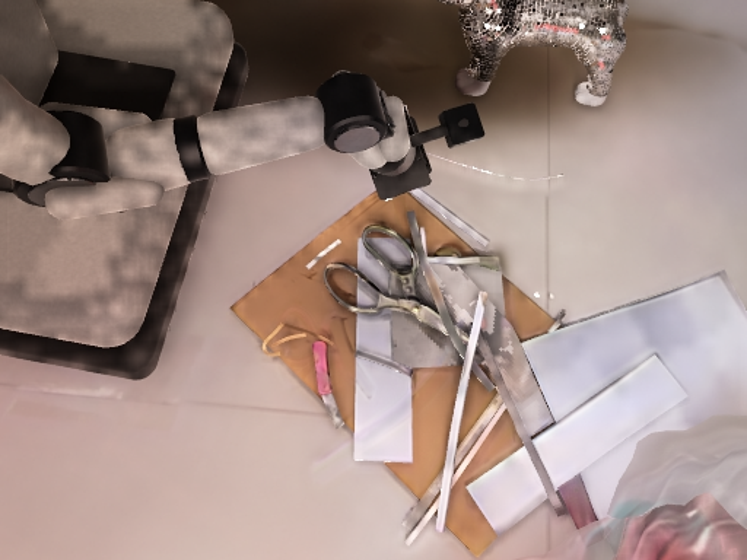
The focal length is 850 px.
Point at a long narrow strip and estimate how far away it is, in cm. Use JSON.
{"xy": [441, 524], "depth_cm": 97.9}
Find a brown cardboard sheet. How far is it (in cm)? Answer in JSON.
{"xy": [282, 296], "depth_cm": 109.9}
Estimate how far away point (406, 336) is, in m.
1.076
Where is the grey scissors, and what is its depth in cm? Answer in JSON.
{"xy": [412, 304], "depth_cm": 107.7}
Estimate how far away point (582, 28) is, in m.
1.154
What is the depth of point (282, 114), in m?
0.827
